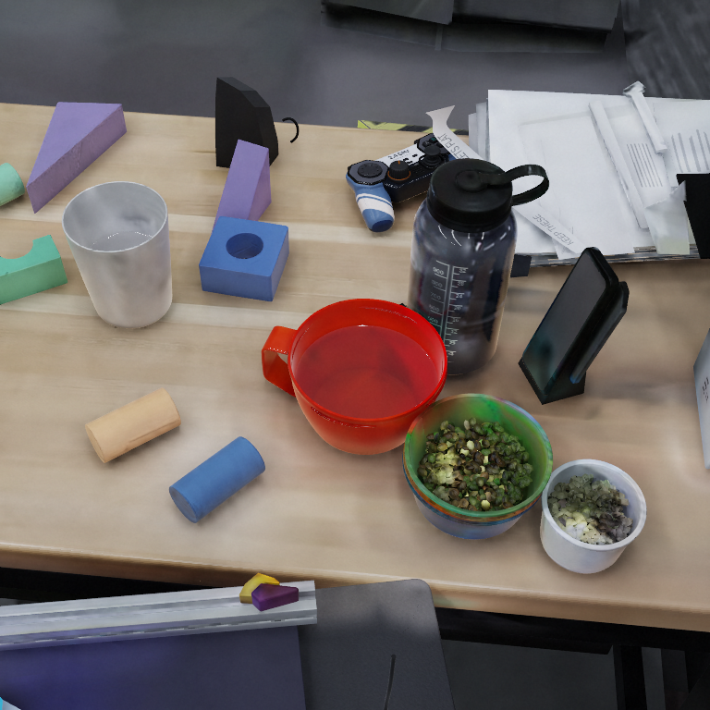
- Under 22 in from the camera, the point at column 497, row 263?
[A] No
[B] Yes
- A
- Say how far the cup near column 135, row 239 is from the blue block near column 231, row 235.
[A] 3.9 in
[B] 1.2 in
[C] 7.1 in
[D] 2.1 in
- A
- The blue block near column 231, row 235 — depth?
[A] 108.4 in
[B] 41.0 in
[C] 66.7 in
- B
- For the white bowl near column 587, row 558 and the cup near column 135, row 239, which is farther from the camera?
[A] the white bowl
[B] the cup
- B
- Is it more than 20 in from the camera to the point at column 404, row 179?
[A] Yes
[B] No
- A
